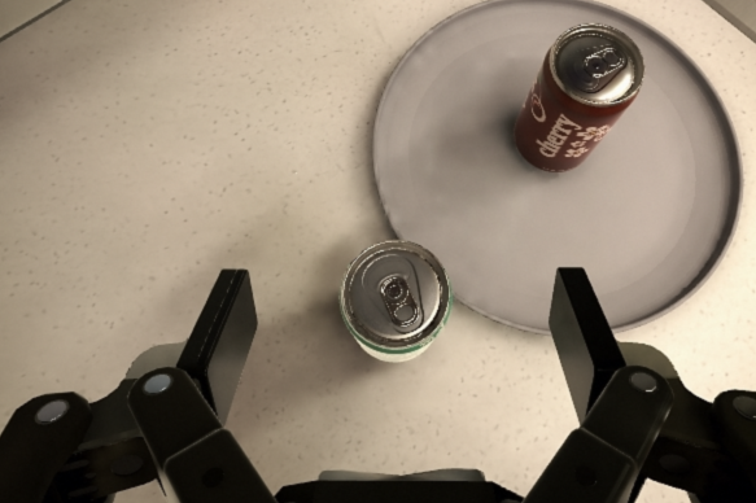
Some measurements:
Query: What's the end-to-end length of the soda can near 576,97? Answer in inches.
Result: 4.2 inches.
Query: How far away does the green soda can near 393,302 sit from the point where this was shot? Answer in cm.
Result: 27.5 centimetres.
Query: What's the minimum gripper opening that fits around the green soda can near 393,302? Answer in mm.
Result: 56 millimetres.
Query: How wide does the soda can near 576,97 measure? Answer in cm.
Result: 5.6 centimetres.
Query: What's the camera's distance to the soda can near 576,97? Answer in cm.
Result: 31.0 centimetres.
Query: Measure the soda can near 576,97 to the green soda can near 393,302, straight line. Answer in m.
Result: 0.150 metres.
